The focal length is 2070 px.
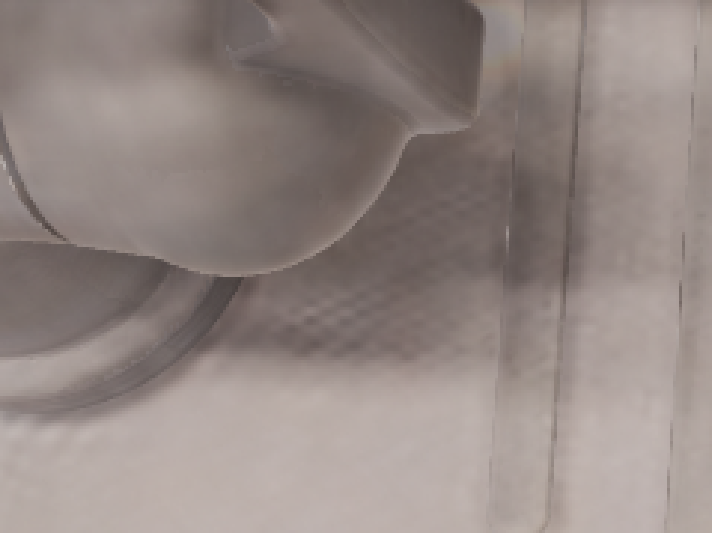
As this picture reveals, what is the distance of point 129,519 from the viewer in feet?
0.712

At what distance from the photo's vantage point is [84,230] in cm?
17.5

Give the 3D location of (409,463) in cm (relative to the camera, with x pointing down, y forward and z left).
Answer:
(2.0, 20.9, -0.5)

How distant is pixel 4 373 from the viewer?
21.7 cm

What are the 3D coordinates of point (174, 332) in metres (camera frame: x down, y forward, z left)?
(0.007, 0.214, 0.019)

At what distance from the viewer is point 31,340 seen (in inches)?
8.29

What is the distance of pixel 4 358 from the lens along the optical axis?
0.216 meters

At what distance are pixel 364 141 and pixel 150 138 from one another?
0.018 metres

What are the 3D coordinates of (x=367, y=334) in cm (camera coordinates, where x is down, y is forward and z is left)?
(0.7, 21.3, -0.1)

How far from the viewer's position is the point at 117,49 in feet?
0.529

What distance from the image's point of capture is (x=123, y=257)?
0.206 meters

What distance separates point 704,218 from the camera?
204 mm

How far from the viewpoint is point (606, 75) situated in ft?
0.694
